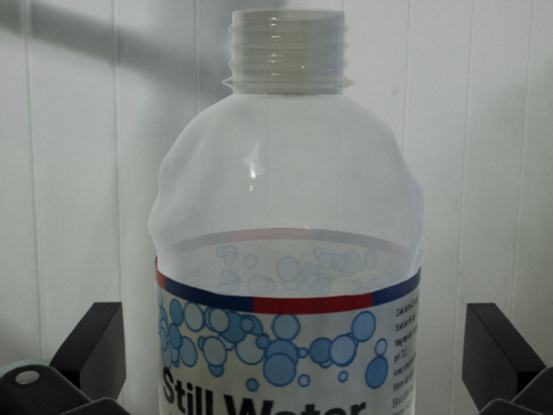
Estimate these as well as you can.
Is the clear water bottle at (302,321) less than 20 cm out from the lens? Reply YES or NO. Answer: YES
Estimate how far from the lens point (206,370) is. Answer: It's 13.7 cm away.
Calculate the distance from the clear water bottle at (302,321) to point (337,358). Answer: roughly 1.1 cm
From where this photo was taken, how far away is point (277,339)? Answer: Depth: 13.0 cm.
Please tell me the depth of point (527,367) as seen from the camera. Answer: 13.1 cm, roughly.
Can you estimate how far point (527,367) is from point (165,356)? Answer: ~7.6 cm
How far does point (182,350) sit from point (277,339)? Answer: Estimated: 2.3 cm.
